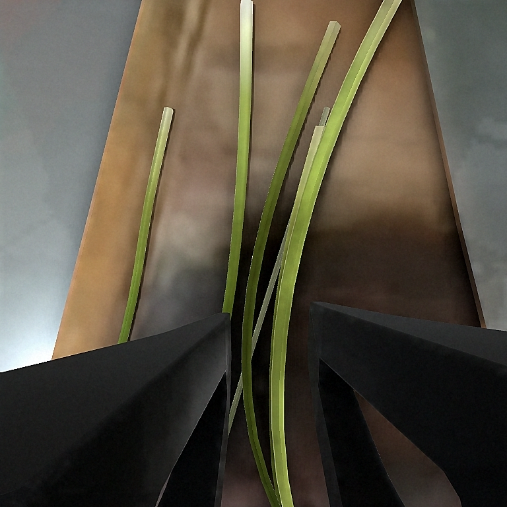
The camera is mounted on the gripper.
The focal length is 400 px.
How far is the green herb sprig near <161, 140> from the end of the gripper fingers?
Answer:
approximately 5.8 cm
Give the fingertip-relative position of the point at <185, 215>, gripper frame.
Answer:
left by 2.2 cm, then up by 2.2 cm, then forward by 2.3 cm
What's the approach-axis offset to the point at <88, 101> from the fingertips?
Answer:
approximately 6.7 cm
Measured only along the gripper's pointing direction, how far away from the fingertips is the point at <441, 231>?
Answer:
approximately 2.1 cm
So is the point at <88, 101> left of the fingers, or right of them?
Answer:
left
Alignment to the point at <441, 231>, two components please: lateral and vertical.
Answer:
right by 4.6 cm, then up by 1.9 cm
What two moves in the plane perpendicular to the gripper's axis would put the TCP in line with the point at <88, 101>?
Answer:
left by 6.0 cm, then up by 5.3 cm
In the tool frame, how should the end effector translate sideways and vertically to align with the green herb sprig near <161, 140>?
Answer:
left by 2.8 cm, then up by 4.1 cm
